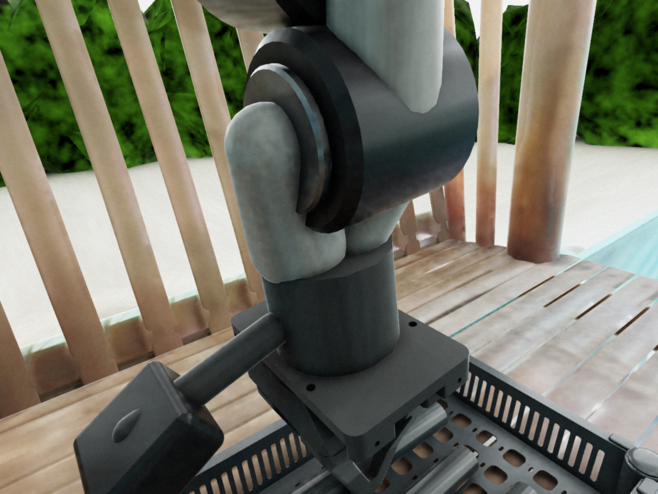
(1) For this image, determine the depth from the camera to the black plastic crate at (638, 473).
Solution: roughly 22.6 cm
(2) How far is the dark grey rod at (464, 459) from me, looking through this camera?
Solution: roughly 26.0 cm
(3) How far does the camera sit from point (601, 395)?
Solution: roughly 33.3 cm
